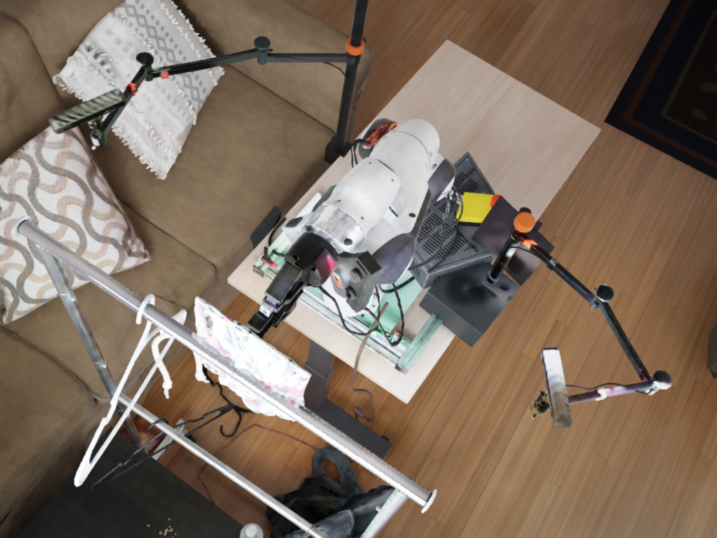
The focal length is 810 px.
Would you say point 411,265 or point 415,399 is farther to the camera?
point 415,399

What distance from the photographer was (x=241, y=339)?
1161 millimetres

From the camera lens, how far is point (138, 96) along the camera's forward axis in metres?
2.641

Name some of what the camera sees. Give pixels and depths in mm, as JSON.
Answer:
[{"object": "black clothes hanger", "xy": [103, 482], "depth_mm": 2070}, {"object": "white patterned cloth", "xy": [215, 328], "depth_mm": 1190}, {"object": "white clothes hanger", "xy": [79, 480], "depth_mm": 1235}, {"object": "clothes rack", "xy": [351, 449], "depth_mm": 1188}, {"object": "dark grey box", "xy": [471, 291], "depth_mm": 2256}]

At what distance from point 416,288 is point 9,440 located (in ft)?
4.015

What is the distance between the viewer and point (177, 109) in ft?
8.939

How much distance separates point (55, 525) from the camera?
7.235 feet

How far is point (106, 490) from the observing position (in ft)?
7.421

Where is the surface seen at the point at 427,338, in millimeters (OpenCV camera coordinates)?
(192, 192, 2258)

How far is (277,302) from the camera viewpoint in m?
1.145

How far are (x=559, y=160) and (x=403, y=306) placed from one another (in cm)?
79.4

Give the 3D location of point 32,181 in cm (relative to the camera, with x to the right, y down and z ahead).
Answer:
(-97.9, -26.4, 243.4)

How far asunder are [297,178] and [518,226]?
1.061 m

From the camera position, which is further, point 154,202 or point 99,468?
point 154,202

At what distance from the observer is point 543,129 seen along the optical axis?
8.874 ft

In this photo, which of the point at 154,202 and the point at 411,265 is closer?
the point at 411,265

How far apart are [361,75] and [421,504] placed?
6.345ft

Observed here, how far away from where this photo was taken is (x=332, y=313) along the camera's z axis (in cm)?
225.8
